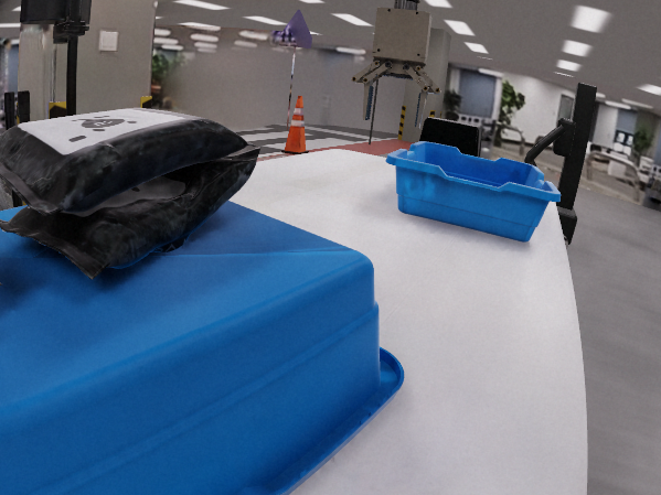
Operator: I want to know how far the blue bin at (x=429, y=171) is from the black packet at (x=78, y=171). (in inches) Just the number.
Robot: 17
Operator: How far is it from the spot at pixel (x=528, y=294) over to the spot at pixel (x=435, y=244)? (in inches) Just the number.
Robot: 5
Operator: In this photo, does the black packet at (x=78, y=171) lie less than 2 inches from the point the shot was taken from? Write 1 for yes and 0 for no.
Robot: 0
Operator: Relative to the camera, is the spot at pixel (x=435, y=244) nearer than the spot at pixel (x=494, y=316)? Write 1 for yes and 0 for no.
Robot: 0
Operator: the blue bin at (x=429, y=171) further than 42 inches from cam
Write 1 for yes and 0 for no.
Robot: 0
Operator: Length of the straight line joining the spot at pixel (x=494, y=316) and the spot at pixel (x=377, y=158)? (in inches) Just the number.
Robot: 30
Operator: Distance of the spot at pixel (x=347, y=189) from camera < 10 inches? Write 1 for yes and 0 for no.
Robot: 0
Operator: How far back from the lens is the spot at pixel (x=167, y=234)? (in inches) Just the number.
Robot: 6
